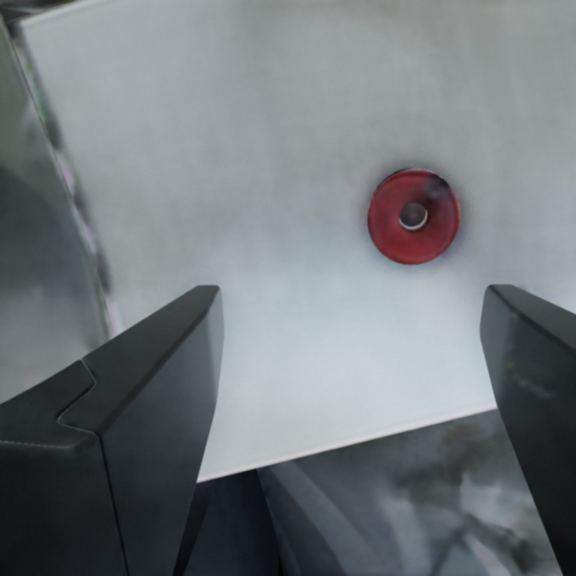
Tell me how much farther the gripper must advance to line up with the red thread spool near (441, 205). approx. 0.034 m
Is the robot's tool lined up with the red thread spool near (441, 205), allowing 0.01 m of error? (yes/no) no
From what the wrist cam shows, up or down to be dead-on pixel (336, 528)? down
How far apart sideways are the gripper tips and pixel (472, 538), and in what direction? right: 0.079 m
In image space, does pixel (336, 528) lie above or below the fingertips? below
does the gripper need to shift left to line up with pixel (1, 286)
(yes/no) yes
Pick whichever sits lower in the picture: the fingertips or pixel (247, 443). pixel (247, 443)
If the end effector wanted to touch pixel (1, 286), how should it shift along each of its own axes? left: 0.079 m, then down: 0.012 m, then forward: 0.031 m
